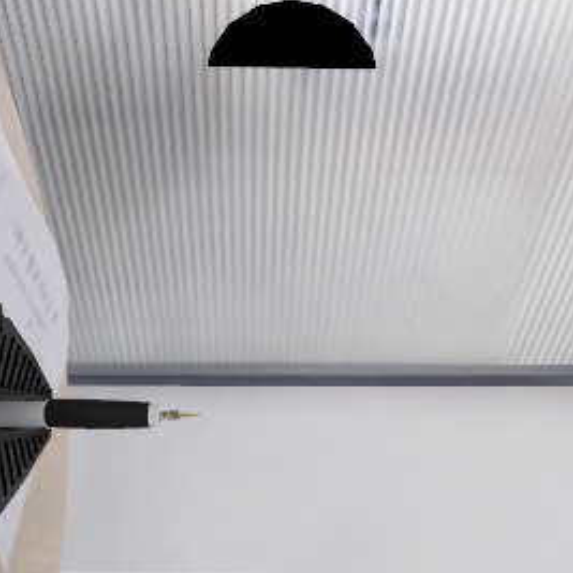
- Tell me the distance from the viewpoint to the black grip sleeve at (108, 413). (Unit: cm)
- 17.8 cm.
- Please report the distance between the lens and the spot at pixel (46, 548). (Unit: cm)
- 48.8 cm.
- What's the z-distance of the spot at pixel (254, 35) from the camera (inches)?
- 0.8 in.
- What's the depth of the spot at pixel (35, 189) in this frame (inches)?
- 20.4 in.
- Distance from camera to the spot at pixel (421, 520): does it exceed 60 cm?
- Yes.
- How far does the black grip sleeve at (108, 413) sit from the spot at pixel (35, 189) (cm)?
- 41.3 cm.
